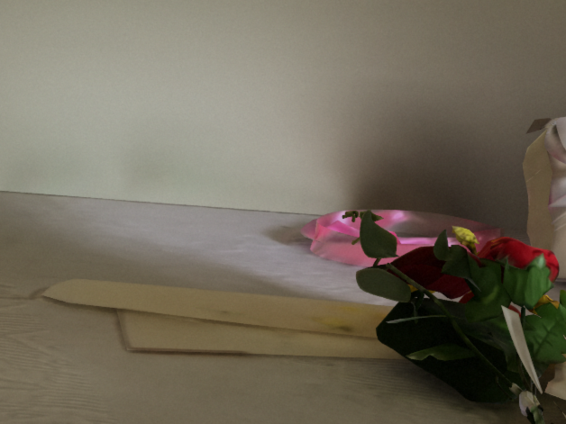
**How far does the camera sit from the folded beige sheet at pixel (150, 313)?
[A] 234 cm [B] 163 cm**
B

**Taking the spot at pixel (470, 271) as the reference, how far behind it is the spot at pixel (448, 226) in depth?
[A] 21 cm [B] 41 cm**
B

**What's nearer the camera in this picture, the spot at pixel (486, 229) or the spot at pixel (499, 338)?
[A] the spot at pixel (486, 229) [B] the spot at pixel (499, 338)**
B

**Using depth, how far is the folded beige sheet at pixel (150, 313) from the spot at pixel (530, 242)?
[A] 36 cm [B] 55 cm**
A

